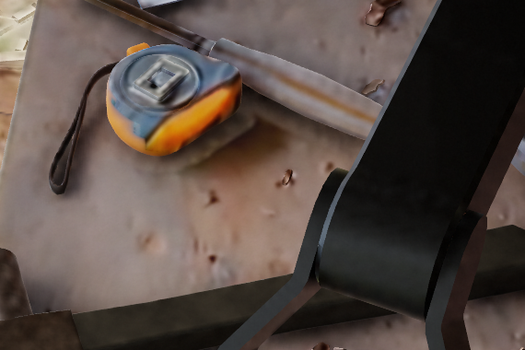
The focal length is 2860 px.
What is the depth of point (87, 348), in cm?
139.3
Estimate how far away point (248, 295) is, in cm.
141.8
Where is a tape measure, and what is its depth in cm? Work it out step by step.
Location: (152, 111)
Endpoints: (119, 61), (154, 155)
Span in the image = √((154 − 119)² + (155 − 61)²) = 100 px
Actual span ≈ 5.3 cm
Depth = focal length × actual span ÷ span in the image = 2860 × 5.3 ÷ 100 = 151.6 cm
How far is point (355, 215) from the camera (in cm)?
87.3
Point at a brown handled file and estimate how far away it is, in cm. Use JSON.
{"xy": [330, 110], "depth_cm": 150.8}
